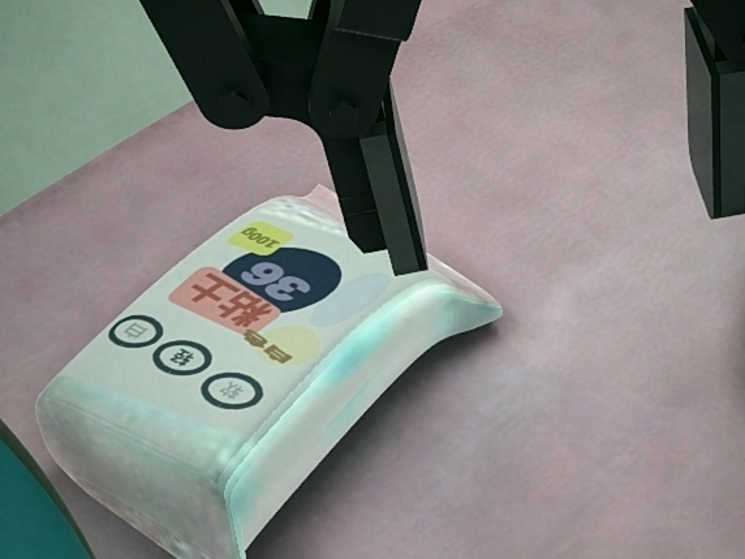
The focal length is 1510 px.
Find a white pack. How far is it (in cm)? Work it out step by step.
Location: (211, 332)
Opposite edges: (170, 269), (335, 444)
Size in the image = sqrt((335 - 170)^2 + (444 - 269)^2) = 241 px
Actual size ≈ 7.4 cm
Distance from the camera = focal length * actual size / size in the image = 1510 * 7.4 / 241 = 46.4 cm
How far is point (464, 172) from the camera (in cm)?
55.1
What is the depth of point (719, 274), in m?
0.526
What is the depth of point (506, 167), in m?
0.553
